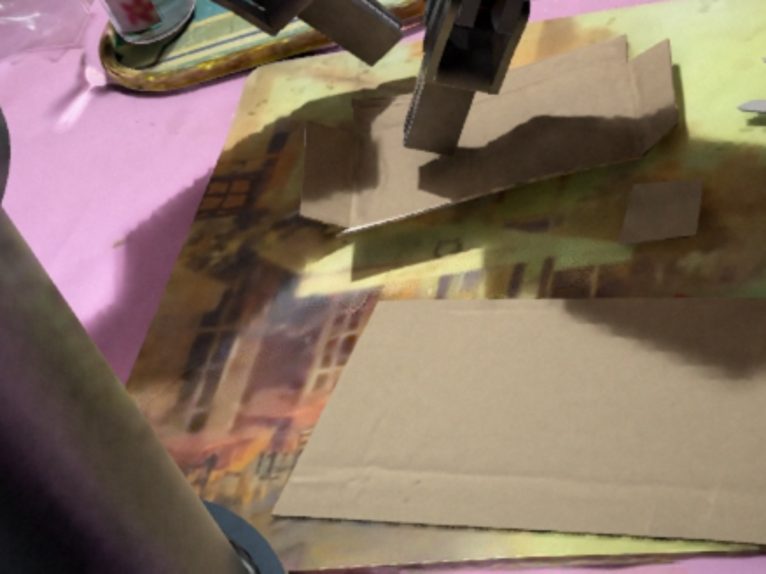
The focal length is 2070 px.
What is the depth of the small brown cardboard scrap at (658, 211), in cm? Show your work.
True size ≈ 3.2 cm
Edges: (626, 214), (699, 208)
Apparent size = √((699 - 626)² + (214 - 208)²) = 73 px
Distance from the camera = focal length × true size / apparent size = 2070 × 3.2 / 73 = 90.7 cm
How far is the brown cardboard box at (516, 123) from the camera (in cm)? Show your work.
True size ≈ 17.4 cm
Edges: (302, 179), (673, 83)
Apparent size = √((673 - 302)² + (179 - 83)²) = 383 px
Distance from the camera = focal length × true size / apparent size = 2070 × 17.4 / 383 = 94.0 cm
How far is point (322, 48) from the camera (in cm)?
106.7
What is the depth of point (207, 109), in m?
1.069
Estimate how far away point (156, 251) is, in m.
0.998
